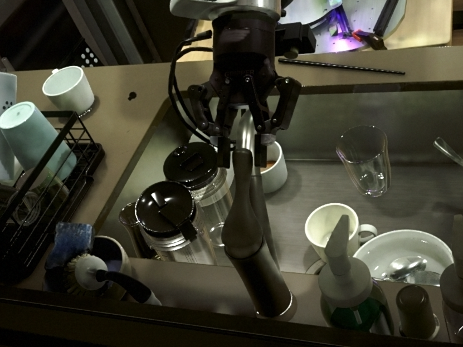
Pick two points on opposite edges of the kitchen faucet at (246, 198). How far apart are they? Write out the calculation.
Actual span ≈ 11.9 cm
Opposite edges: (238, 258), (252, 156)
Span in the image = √((252 − 238)² + (258 − 156)²) = 103 px
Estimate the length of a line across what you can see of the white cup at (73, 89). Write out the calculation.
Actual span ≈ 8.3 cm
Opposite edges: (50, 101), (88, 82)
Span in the image = √((88 − 50)² + (101 − 82)²) = 42 px
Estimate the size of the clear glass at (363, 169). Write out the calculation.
Actual span ≈ 13.0 cm
Opposite edges: (359, 125), (367, 196)
Span in the image = √((367 − 359)² + (196 − 125)²) = 71 px
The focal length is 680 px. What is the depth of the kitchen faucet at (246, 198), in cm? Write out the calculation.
Depth = focal length × actual span ÷ span in the image = 680 × 11.9 ÷ 103 = 78.6 cm
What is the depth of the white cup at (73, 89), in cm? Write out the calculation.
Depth = focal length × actual span ÷ span in the image = 680 × 8.3 ÷ 42 = 134.4 cm
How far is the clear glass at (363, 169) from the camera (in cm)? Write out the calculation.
Depth = focal length × actual span ÷ span in the image = 680 × 13.0 ÷ 71 = 124.5 cm
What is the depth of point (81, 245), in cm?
100.9
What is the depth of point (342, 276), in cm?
73.5
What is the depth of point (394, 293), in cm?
84.9
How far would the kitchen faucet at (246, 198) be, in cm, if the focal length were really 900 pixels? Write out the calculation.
Depth = focal length × actual span ÷ span in the image = 900 × 11.9 ÷ 103 = 104.0 cm
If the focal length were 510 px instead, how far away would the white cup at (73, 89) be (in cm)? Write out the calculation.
Depth = focal length × actual span ÷ span in the image = 510 × 8.3 ÷ 42 = 100.8 cm
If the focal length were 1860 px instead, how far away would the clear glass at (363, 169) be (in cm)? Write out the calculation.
Depth = focal length × actual span ÷ span in the image = 1860 × 13.0 ÷ 71 = 340.6 cm
